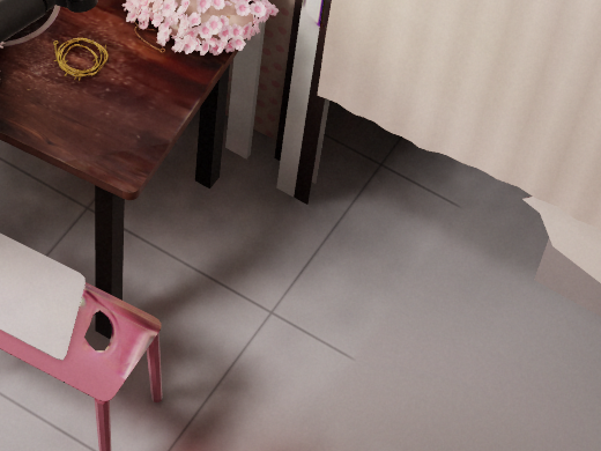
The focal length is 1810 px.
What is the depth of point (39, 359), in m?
4.276
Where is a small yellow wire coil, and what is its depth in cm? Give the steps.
Position in the image: (68, 72)
Opposite edges: (54, 61), (108, 57)
Apparent size = √((108 − 54)² + (61 − 57)²) = 54 px
True size ≈ 13.0 cm
Depth = focal length × true size / apparent size = 1810 × 13.0 / 54 = 435.7 cm
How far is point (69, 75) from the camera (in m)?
4.325
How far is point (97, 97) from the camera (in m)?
4.293
